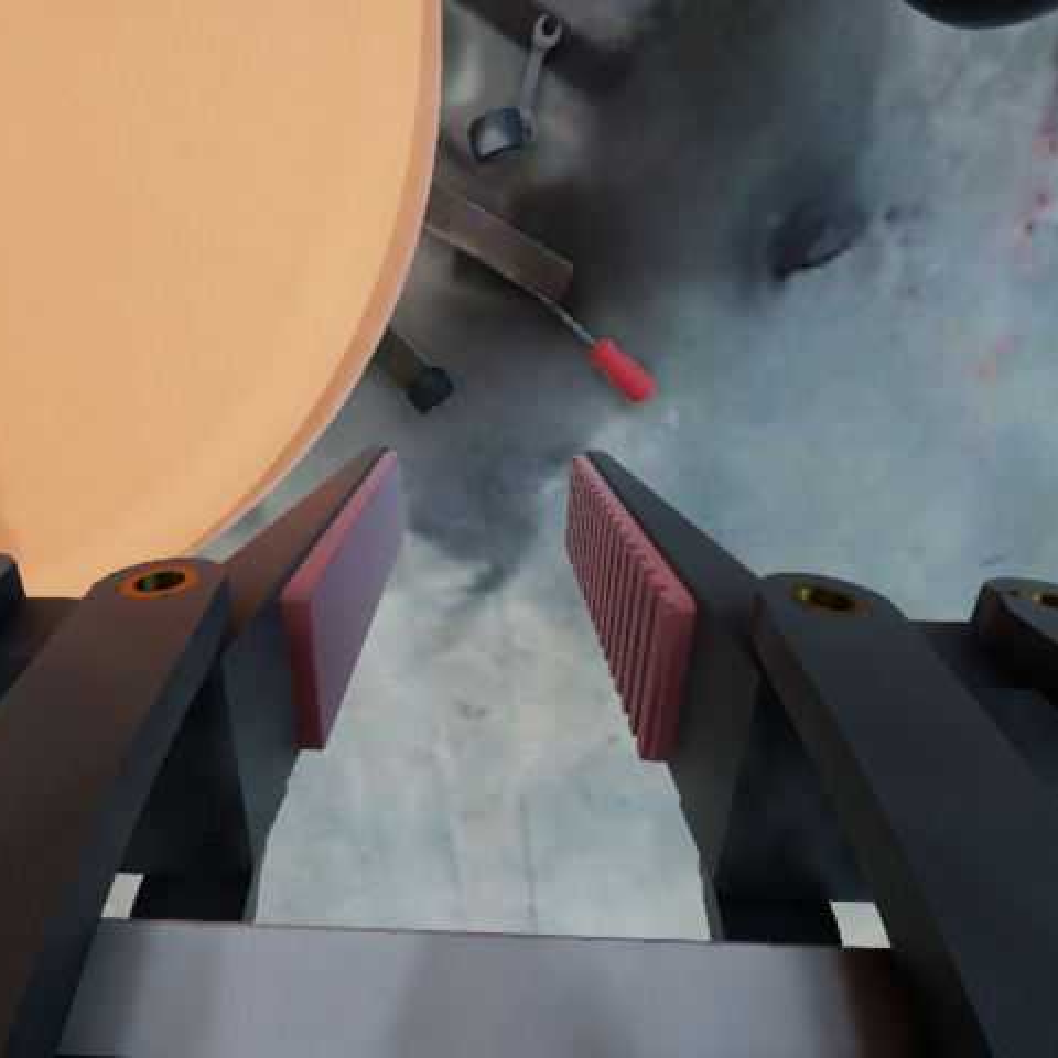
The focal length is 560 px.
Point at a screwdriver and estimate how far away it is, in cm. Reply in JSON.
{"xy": [607, 353], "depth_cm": 53.7}
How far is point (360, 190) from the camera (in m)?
0.117
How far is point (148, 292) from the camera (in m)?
0.118
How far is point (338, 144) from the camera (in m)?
0.114
